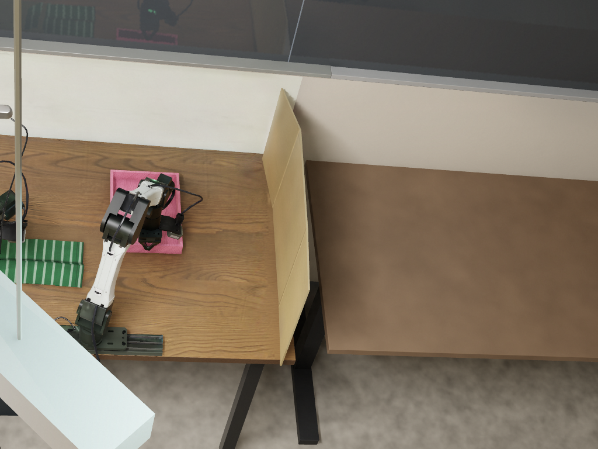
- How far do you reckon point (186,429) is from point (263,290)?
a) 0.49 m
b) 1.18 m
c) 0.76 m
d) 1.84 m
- c
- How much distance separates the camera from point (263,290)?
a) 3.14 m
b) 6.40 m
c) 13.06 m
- a
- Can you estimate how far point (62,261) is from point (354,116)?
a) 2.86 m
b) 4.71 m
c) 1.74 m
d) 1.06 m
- d
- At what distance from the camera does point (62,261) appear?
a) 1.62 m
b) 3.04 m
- b
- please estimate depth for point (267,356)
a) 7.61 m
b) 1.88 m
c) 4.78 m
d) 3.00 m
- d
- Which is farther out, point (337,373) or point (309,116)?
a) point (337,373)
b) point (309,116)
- a
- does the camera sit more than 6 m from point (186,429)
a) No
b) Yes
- a
